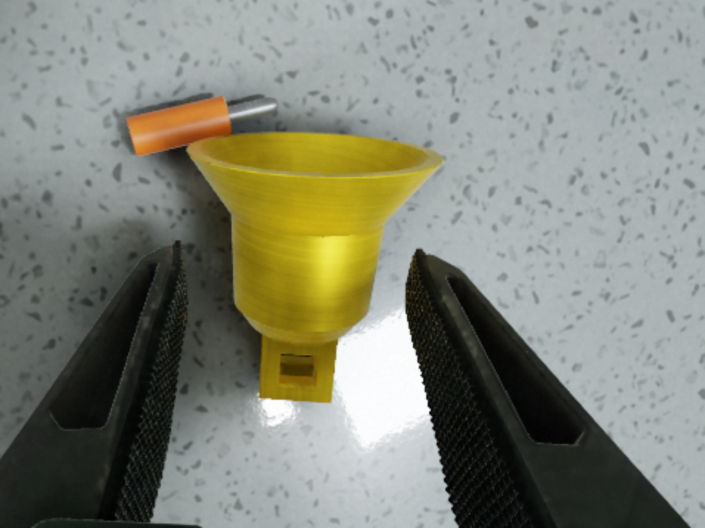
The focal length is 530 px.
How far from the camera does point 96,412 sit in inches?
3.41

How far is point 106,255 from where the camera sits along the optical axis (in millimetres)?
128

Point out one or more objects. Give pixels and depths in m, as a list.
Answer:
- bell (286,195): 0.096 m

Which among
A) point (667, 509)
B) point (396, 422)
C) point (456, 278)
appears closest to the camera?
point (667, 509)

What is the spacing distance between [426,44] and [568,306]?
0.085 m

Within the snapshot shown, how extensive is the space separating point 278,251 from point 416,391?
7.3 centimetres

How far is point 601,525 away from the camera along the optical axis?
70mm

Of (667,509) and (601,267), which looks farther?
(601,267)

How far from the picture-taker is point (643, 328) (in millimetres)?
181

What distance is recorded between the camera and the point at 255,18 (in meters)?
0.136

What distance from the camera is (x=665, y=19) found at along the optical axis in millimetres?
173

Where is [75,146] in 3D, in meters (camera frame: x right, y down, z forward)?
(-0.070, -0.029, 0.123)

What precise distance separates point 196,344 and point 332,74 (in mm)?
79

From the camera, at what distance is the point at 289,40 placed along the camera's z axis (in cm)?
13.9

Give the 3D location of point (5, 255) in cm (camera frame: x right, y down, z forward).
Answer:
(-8.8, -0.2, 11.9)

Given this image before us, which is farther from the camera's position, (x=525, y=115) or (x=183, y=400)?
(x=525, y=115)

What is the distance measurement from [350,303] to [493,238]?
0.062 meters

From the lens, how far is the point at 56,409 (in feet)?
0.238
